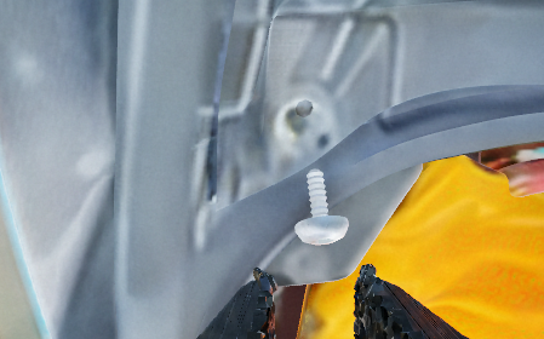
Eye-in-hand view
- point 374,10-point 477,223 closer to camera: point 374,10
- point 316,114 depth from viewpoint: 12.8 cm
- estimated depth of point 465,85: 12.9 cm
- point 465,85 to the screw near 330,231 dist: 4.4 cm
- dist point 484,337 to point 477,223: 3.4 cm
